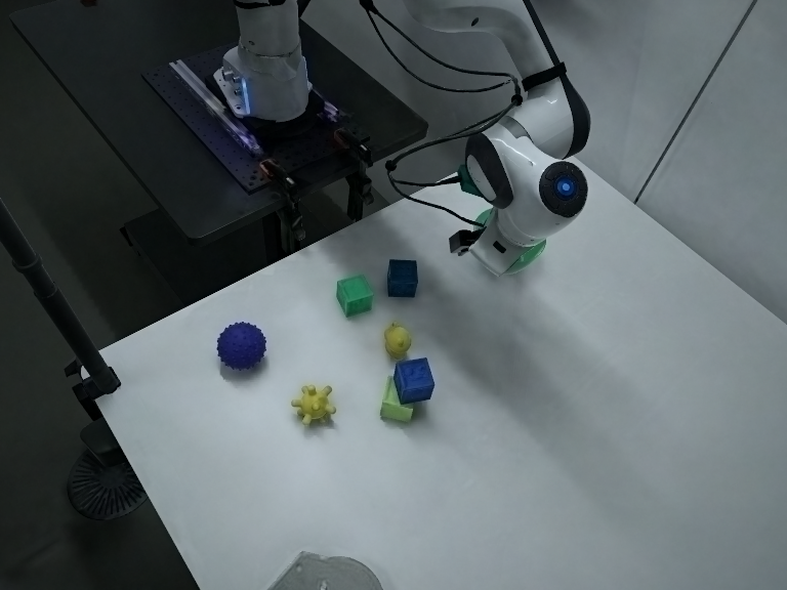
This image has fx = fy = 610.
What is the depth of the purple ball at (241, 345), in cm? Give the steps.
True size ≈ 8.3 cm
Opposite edges: (221, 360), (261, 331)
Size in the image = √((261 − 221)² + (360 − 331)²) = 49 px
Depth = focal length × true size / size in the image = 610 × 8.3 / 49 = 103.3 cm
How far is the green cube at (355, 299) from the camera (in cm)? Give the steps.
True size ≈ 7.4 cm
Opposite edges: (349, 277), (360, 313)
Size in the image = √((360 − 349)² + (313 − 277)²) = 38 px
Depth = focal length × true size / size in the image = 610 × 7.4 / 38 = 118.8 cm
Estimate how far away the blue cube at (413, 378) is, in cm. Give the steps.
True size ≈ 7.4 cm
Opposite edges: (410, 359), (417, 401)
Size in the image = √((417 − 410)² + (401 − 359)²) = 43 px
Depth = focal length × true size / size in the image = 610 × 7.4 / 43 = 105.0 cm
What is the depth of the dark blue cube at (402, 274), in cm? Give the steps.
True size ≈ 7.3 cm
Opposite edges: (401, 296), (403, 260)
Size in the image = √((403 − 401)² + (296 − 260)²) = 36 px
Depth = focal length × true size / size in the image = 610 × 7.3 / 36 = 123.7 cm
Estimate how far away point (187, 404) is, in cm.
103.9
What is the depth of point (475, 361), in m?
1.148
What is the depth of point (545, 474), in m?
1.030
